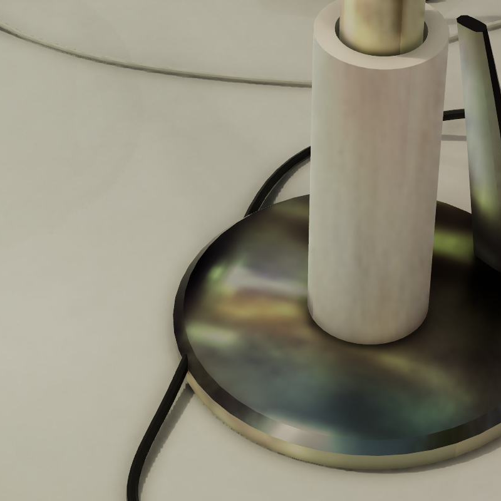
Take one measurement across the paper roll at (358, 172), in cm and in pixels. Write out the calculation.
True size ≈ 5.7 cm
Edge pixels: (310, 171), (438, 174)
Apparent size = sqrt((438 - 310)^2 + (174 - 171)^2) = 128 px
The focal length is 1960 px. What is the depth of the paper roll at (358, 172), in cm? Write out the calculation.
Depth = focal length * true size / apparent size = 1960 * 5.7 / 128 = 87.3 cm
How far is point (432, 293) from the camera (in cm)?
94.9
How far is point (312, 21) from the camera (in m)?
1.148
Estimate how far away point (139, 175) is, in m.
1.035
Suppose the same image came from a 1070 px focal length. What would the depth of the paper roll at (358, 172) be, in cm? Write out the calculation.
Depth = focal length * true size / apparent size = 1070 * 5.7 / 128 = 47.6 cm
